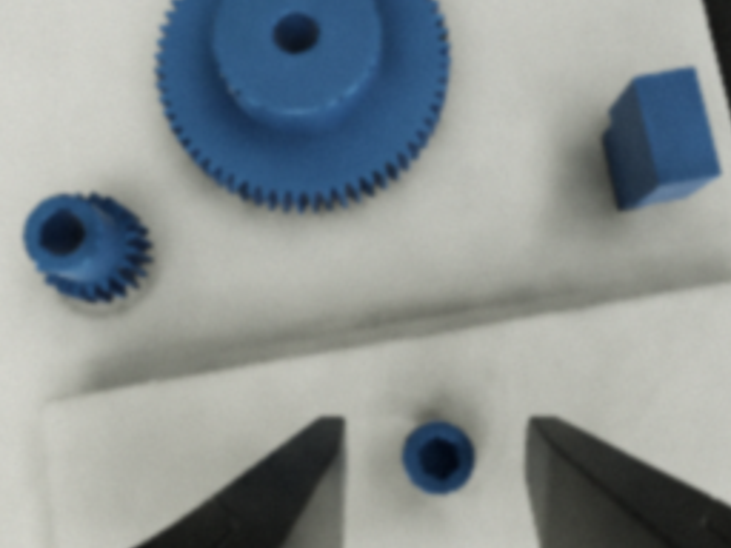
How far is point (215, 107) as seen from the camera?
15.0 centimetres

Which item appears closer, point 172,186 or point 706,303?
point 706,303

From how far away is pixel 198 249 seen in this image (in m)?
0.155

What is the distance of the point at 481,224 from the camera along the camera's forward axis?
15.5cm

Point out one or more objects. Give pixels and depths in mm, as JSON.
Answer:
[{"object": "small blue gear", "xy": [89, 246], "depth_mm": 135}, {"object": "small blue peg", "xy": [435, 449], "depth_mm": 124}, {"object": "large blue gear", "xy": [264, 81], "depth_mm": 140}]

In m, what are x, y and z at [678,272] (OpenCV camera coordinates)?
(0.067, 0.000, 0.152)

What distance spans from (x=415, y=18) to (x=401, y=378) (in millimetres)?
76

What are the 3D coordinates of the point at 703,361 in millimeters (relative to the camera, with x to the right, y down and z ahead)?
(65, 17, 135)

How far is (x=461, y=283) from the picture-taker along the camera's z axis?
0.152 m

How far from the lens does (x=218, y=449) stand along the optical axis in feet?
0.441

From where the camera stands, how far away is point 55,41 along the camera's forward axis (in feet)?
0.541

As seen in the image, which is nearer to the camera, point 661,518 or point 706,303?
point 661,518

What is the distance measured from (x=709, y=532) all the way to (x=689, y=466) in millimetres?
73

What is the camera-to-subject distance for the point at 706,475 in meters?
0.131

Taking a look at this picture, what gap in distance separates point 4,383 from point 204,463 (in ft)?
0.169

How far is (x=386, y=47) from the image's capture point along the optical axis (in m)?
0.152
